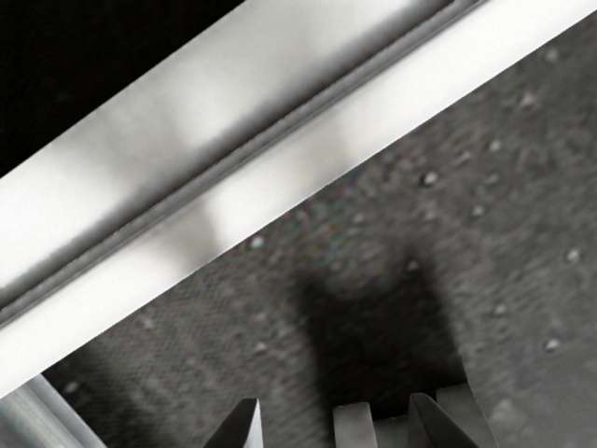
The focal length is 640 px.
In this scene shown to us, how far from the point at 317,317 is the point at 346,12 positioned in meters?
0.117

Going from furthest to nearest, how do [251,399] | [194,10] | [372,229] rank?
[372,229] > [194,10] > [251,399]

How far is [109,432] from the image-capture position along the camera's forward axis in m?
0.229

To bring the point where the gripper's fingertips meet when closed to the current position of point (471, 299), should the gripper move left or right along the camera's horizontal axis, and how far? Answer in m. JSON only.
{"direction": "right", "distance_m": 0.051}

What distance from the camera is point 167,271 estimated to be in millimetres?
132

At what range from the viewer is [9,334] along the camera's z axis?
5.34 inches

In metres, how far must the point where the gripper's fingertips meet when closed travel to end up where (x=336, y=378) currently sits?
0.109

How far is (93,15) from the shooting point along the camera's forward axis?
187 millimetres

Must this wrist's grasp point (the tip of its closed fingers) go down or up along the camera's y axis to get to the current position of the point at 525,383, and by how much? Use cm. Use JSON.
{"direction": "down", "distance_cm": 2.0}

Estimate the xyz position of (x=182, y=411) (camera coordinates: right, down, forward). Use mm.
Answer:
(-41, 66, 227)

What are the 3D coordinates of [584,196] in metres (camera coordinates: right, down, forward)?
(0.091, -0.009, 0.204)

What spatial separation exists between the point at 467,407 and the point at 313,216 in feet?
0.264

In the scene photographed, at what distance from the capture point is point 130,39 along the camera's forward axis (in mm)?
189

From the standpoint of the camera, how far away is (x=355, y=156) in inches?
4.91

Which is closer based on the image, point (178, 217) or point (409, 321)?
point (178, 217)

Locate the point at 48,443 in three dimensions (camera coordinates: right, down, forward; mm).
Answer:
(-80, 70, 205)

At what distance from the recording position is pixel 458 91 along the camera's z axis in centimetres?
12.1

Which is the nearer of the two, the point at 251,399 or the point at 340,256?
the point at 251,399

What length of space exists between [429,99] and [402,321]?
0.111m

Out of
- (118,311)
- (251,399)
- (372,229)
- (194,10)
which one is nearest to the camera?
(251,399)

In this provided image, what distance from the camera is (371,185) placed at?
0.664ft

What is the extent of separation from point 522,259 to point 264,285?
0.085 metres

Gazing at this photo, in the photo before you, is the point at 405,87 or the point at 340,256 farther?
the point at 340,256

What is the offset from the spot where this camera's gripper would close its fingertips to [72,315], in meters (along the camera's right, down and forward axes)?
(-0.054, -0.017, 0.019)

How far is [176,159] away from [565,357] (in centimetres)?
15.8

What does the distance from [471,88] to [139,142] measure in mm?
67

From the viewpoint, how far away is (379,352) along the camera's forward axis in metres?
0.220
